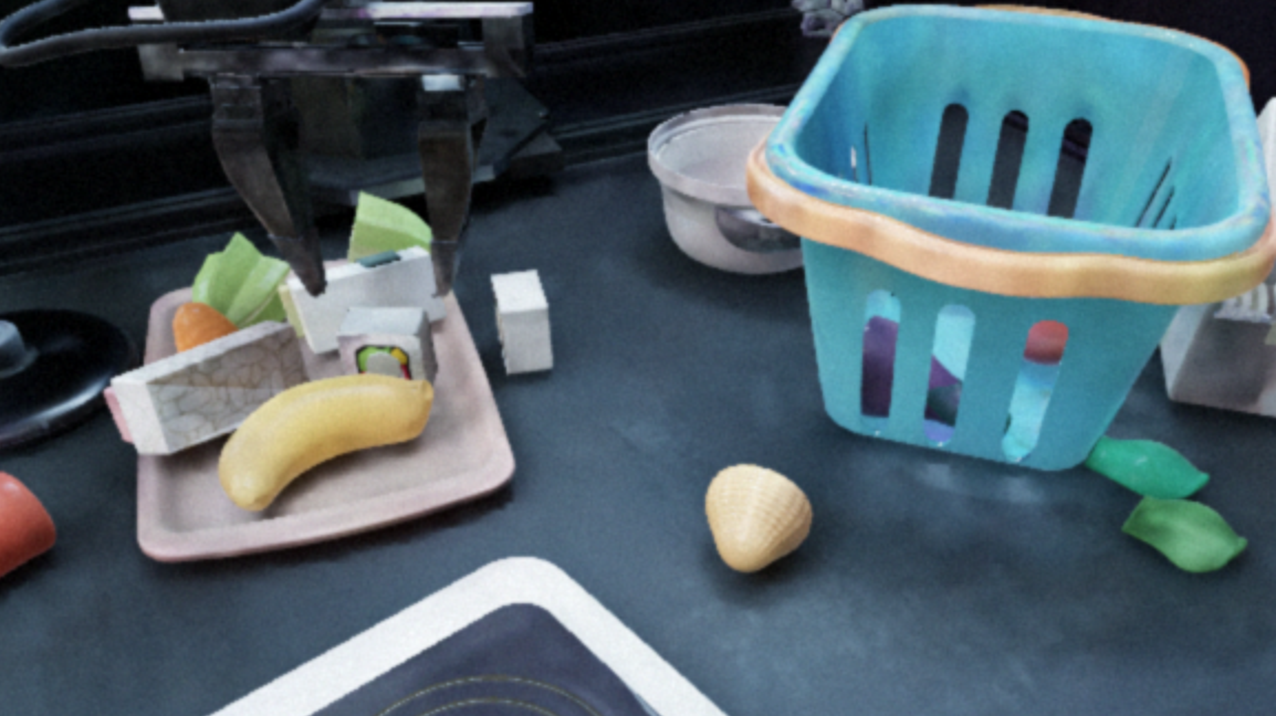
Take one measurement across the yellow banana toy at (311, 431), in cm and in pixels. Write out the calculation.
True size: about 9.0 cm
Edge pixels: (219, 476), (420, 380)
Apparent size = sqrt((420 - 219)^2 + (476 - 380)^2) = 223 px
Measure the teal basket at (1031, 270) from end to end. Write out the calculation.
True size: about 17.9 cm
Edge pixels: (745, 184), (1266, 278)
Apparent size = sqrt((1266 - 745)^2 + (278 - 184)^2) = 529 px
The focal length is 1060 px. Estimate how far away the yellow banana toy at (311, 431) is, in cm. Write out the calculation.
Distance from the camera = focal length * true size / apparent size = 1060 * 9.0 / 223 = 42.8 cm
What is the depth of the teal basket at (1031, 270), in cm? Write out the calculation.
Distance from the camera = focal length * true size / apparent size = 1060 * 17.9 / 529 = 35.9 cm
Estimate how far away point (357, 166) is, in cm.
62.5
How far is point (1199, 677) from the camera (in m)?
0.37
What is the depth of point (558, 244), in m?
0.62
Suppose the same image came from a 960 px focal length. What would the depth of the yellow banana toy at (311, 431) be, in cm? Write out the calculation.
Distance from the camera = focal length * true size / apparent size = 960 * 9.0 / 223 = 38.7 cm
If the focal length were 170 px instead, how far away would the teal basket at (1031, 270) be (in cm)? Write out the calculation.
Distance from the camera = focal length * true size / apparent size = 170 * 17.9 / 529 = 5.8 cm
